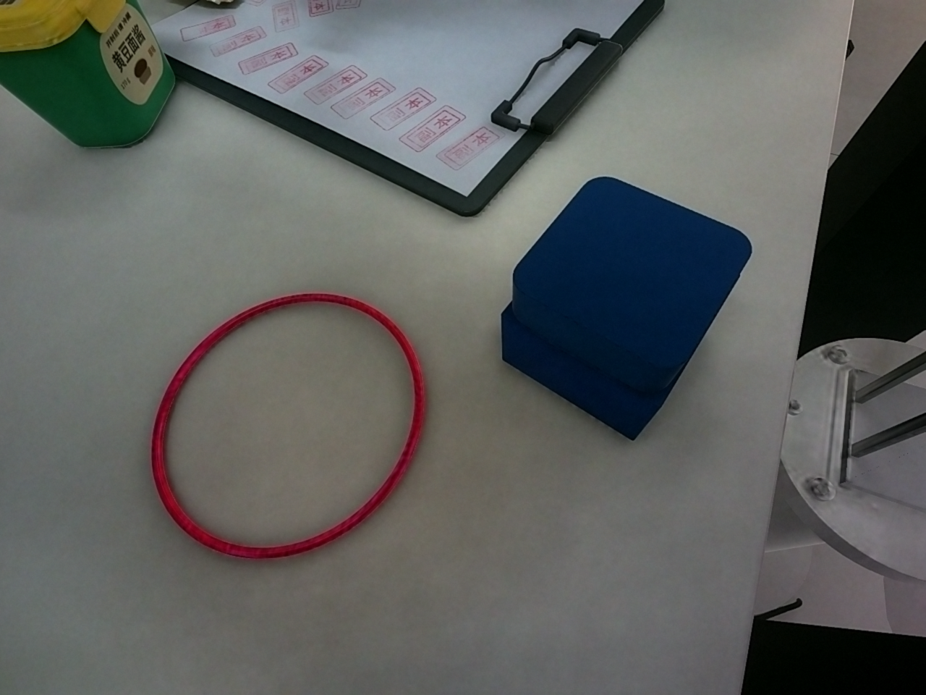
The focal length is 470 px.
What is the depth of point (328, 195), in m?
0.257
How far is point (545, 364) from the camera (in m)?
0.177
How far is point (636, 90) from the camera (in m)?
0.275
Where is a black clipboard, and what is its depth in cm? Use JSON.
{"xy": [621, 38], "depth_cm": 29.2}
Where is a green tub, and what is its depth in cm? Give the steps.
Position in the image: (70, 97)
Endpoints: (33, 111), (165, 56)
Size in the image = √((165 − 33)² + (111 − 56)²) = 143 px
Physical size ≈ 8.2 cm
Depth = focal length × physical size / size in the image = 470 × 8.2 / 143 = 27.0 cm
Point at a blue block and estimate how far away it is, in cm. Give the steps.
Position in the image: (625, 244)
Endpoints: (554, 392), (670, 201)
Size in the image = √((670 − 554)² + (392 − 201)²) = 223 px
Physical size ≈ 8.0 cm
Depth = focal length × physical size / size in the image = 470 × 8.0 / 223 = 16.9 cm
